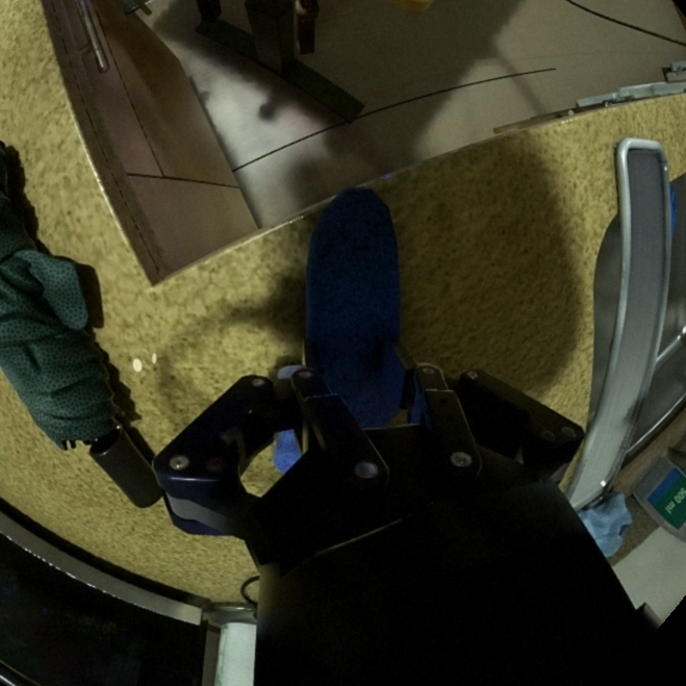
Q1. how much distance between gripper fingers and the cabinet door located at (162, 126)
Use inches.
A1. Approx. 16.4 inches

